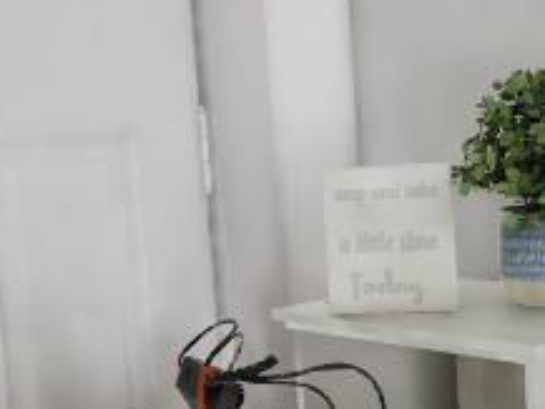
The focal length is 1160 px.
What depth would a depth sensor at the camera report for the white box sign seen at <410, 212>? Its depth is about 1.33 metres.
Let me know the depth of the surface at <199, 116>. It's roughly 1.55 metres from the lens.
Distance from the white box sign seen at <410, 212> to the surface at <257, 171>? Just about 0.32 metres.
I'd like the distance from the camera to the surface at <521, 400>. That's 1.53 metres.
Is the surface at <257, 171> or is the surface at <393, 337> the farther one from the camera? The surface at <257, 171> is deeper.
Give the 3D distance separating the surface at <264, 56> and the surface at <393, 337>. Looks like 0.50 metres.
